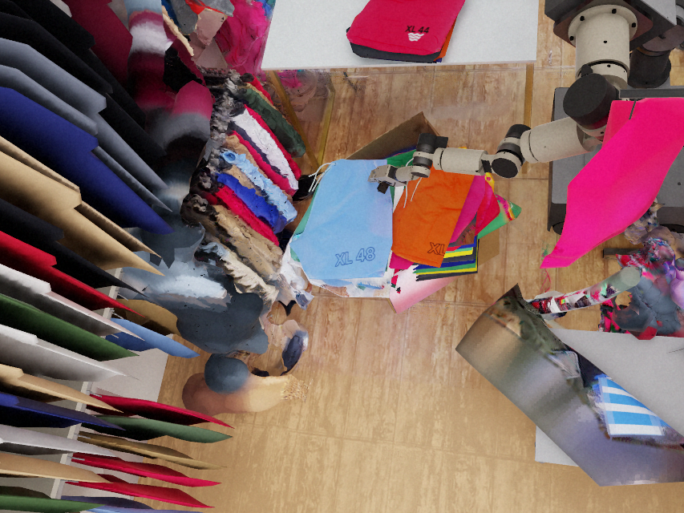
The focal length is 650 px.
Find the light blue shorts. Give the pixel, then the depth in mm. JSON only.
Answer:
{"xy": [358, 223], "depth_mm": 2140}

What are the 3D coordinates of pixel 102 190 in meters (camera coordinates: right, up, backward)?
(-0.559, 0.154, -1.512)

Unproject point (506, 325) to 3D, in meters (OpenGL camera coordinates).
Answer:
(0.506, -0.211, -2.001)

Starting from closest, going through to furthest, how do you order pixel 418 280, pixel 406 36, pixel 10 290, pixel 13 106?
pixel 13 106, pixel 10 290, pixel 406 36, pixel 418 280

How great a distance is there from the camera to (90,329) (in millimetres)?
1589

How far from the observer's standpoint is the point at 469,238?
207.0cm

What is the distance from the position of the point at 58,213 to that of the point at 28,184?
0.394 feet

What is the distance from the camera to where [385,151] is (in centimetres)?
254.8

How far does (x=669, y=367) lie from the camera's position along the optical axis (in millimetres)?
1897

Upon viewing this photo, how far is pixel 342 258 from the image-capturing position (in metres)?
2.104

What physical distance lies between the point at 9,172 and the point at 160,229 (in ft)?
1.722

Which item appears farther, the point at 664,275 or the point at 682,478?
the point at 664,275

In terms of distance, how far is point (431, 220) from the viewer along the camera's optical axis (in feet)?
6.853

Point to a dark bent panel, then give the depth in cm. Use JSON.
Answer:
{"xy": [510, 342], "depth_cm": 196.9}

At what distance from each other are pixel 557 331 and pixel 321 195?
2.881 ft

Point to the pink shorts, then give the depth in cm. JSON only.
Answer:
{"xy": [479, 183], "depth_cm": 211.6}

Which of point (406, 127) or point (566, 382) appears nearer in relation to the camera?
point (566, 382)

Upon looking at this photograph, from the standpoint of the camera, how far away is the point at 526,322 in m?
1.990

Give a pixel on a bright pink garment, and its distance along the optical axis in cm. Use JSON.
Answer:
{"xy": [620, 203], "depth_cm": 145.1}

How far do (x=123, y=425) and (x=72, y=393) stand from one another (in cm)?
49.7

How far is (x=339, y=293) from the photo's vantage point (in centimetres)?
214.5
